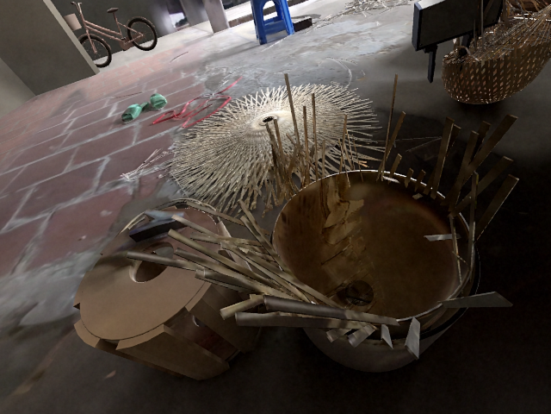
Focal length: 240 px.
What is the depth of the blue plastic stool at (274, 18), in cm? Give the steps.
True size: about 27.2 cm
Edges: (254, 22), (290, 16)
Apparent size = sqrt((290 - 254)^2 + (22 - 16)^2) = 36 px
Distance from the camera = focal length * true size / apparent size = 240 * 27.2 / 36 = 181.3 cm
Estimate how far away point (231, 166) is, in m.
0.687
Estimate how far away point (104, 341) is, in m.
0.239
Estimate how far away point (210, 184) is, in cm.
66.5
